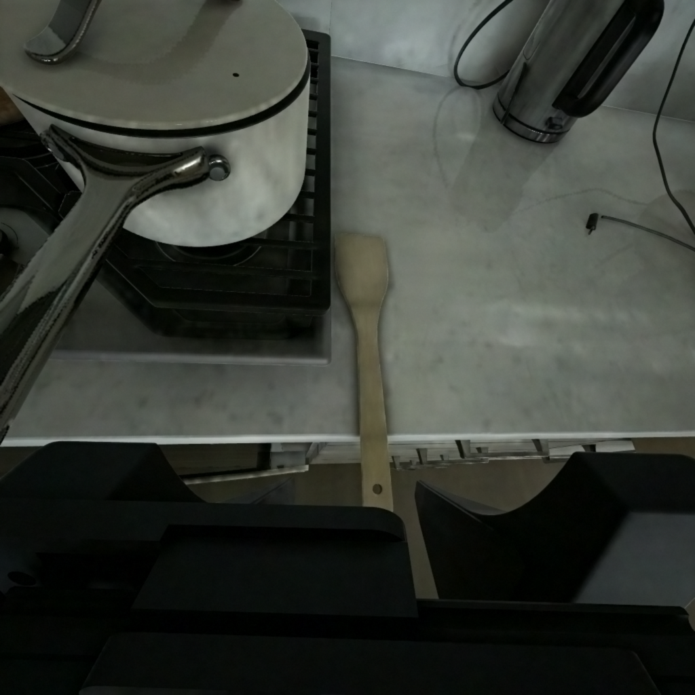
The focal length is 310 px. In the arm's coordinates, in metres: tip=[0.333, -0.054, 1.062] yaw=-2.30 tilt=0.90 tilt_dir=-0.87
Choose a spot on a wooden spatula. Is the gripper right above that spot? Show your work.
Wooden spatula: at (364, 295)
Where the gripper would land: (302, 482)
Offset right in the image ~ 0.028 m
Offset up in the image ~ 0.188 m
Image right, in the arm's axes = (cos(yaw), sin(yaw)) = (cos(-2.30), sin(-2.30)) = (-0.666, -0.746)
Image up, in the arm's axes = (-sin(yaw), cos(yaw)) = (0.746, -0.666)
Move = offset right * image right + offset up * image up = 0.028 * (-0.666, -0.746) + 0.188 * (0.746, -0.666) = (0.122, -0.146) m
Target = tip + move = (0.333, -0.054) + (0.122, -0.146) = (0.455, -0.200) m
Distance to move = sqrt(0.122**2 + (-0.146)**2) = 0.190 m
Lined up (within 0.02 m)? 0.190 >= 0.02, so no
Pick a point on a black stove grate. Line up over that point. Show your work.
Black stove grate: at (321, 239)
Where the gripper would land: (302, 482)
Offset right in the image ~ -0.023 m (measured in the arm's xy plane; from this camera angle, the point appears right of the landing spot)
Offset up in the image ~ 0.219 m
Image right, in the arm's axes = (cos(yaw), sin(yaw)) = (cos(-2.30), sin(-2.30)) = (-0.666, -0.746)
Image up, in the arm's axes = (-sin(yaw), cos(yaw)) = (0.746, -0.666)
Move = offset right * image right + offset up * image up = -0.023 * (-0.666, -0.746) + 0.219 * (0.746, -0.666) = (0.179, -0.129) m
Target = tip + move = (0.333, -0.054) + (0.179, -0.129) = (0.512, -0.183) m
Distance to move = sqrt(0.179**2 + (-0.129)**2) = 0.221 m
Lined up to begin with (within 0.02 m)? 0.221 >= 0.02, so no
